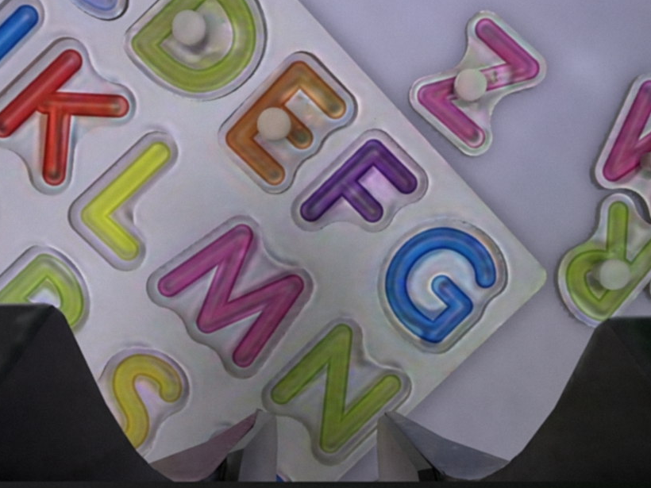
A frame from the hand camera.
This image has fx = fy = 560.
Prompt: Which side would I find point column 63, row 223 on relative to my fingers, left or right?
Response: left

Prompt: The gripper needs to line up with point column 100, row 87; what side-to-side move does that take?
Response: left 0.077 m

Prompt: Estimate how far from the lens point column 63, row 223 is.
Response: 0.191 m

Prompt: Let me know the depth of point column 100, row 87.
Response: 0.192 m

